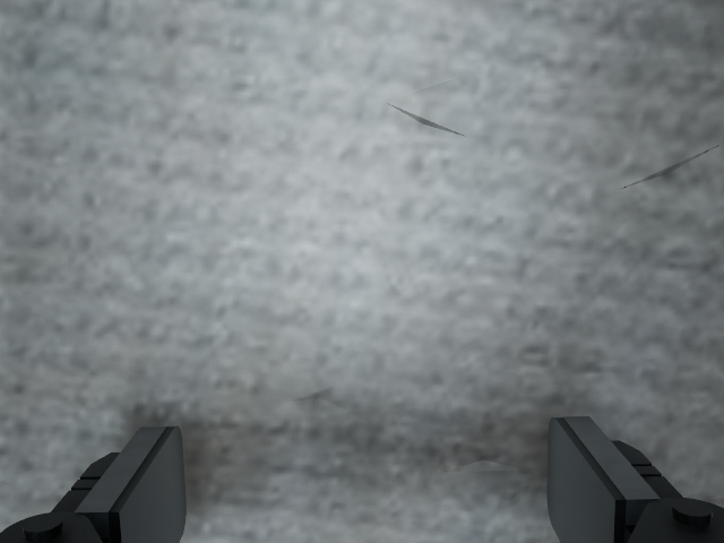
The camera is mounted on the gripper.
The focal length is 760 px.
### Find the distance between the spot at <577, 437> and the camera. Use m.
0.133 m

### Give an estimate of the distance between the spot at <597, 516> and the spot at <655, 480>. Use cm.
1.4 cm

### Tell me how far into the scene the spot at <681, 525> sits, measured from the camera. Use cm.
10.0 cm

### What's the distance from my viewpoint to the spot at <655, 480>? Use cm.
12.5 cm

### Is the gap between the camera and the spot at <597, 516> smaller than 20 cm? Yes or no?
yes

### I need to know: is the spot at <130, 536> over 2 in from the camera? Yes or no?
yes

